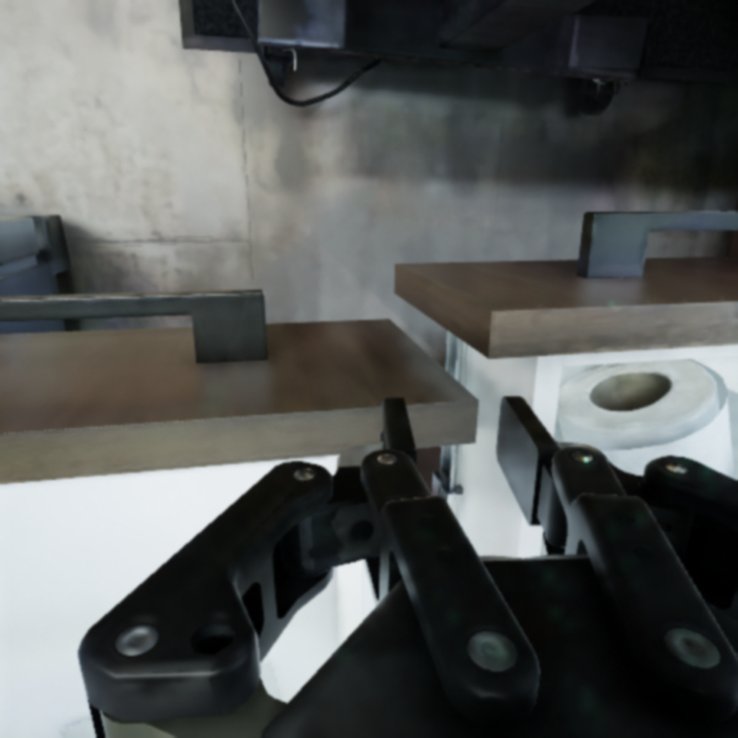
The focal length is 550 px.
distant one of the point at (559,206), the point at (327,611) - The point at (559,206)
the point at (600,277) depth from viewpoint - 29.2 cm
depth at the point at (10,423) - 19.6 cm
